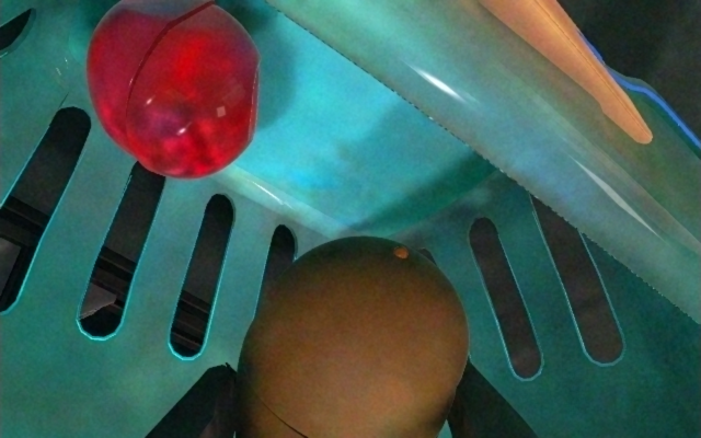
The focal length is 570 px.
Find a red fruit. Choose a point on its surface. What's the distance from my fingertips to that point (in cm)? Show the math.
Where the fingertips would meet: pixel (343, 382), depth ≈ 12.8 cm
Red fruit: pixel (174, 106), depth ≈ 15.0 cm
Ahead = object depth - fingertip depth = 15.0 - 12.8 = 2.2 cm
Right of the fingertips ≈ -4.5 cm
Down from the fingertips ≈ -6.7 cm
Total distance = √(ahead² + right² + down²) = √(2.2² + (-4.5)² + (-6.7)²) = 8.4 cm
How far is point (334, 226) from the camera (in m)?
0.27
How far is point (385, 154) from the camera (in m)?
0.23
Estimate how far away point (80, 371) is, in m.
0.18
